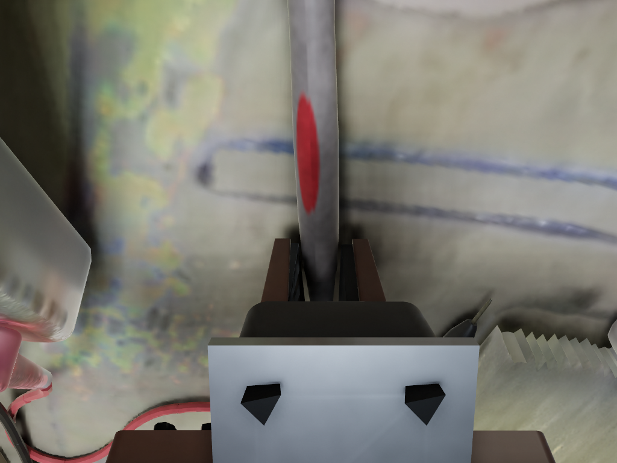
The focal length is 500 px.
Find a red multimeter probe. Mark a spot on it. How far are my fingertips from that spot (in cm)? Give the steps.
Where the fingertips would meet: at (320, 278), depth ~ 14.2 cm
Red multimeter probe: at (306, 48), depth ~ 10.1 cm
Forward = object depth - fingertip depth = 10.1 - 14.2 = -4.1 cm
Right of the fingertips ~ -0.4 cm
Down from the fingertips ~ -5.0 cm
Total distance = sqrt(forward**2 + right**2 + down**2) = sqrt((-4.1)**2 + (-0.4)**2 + (-5.0)**2) = 6.5 cm
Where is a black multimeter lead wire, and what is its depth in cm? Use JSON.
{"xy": [18, 440], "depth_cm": 19.5}
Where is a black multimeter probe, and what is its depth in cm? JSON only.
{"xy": [461, 330], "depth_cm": 16.2}
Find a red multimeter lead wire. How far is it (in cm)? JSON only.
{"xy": [172, 407], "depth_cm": 18.8}
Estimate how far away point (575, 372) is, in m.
0.162
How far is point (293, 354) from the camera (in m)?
0.050
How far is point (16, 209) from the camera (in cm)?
9.8
